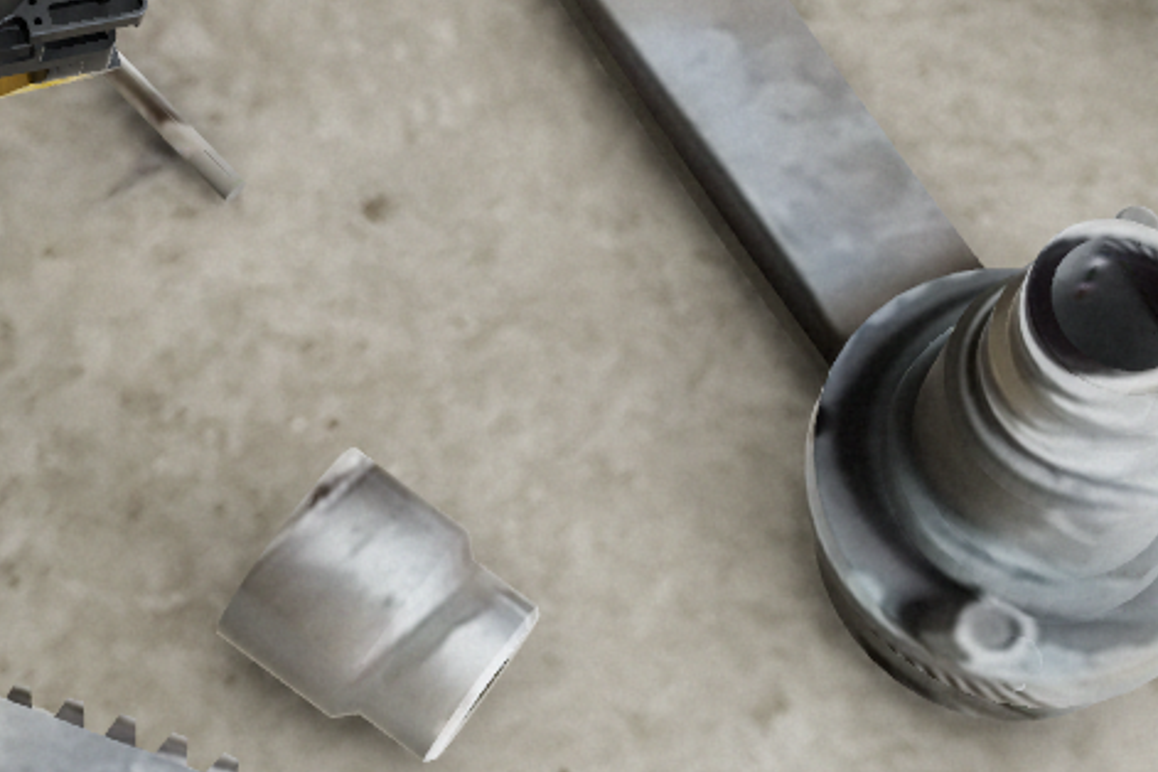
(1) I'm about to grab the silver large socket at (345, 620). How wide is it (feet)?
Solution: 0.2
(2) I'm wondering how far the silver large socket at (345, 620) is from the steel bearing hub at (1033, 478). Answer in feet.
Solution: 0.6
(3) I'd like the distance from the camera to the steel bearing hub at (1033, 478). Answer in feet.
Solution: 4.0
